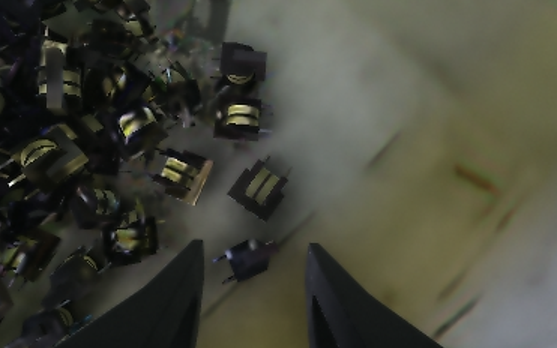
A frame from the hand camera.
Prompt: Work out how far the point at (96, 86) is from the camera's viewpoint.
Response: 11 centimetres

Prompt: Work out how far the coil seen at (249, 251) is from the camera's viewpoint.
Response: 11 centimetres

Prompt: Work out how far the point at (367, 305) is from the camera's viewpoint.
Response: 8 centimetres

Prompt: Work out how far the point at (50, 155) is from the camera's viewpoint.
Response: 10 centimetres

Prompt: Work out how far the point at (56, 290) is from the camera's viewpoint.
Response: 10 centimetres

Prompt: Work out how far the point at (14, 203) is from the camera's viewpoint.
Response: 11 centimetres

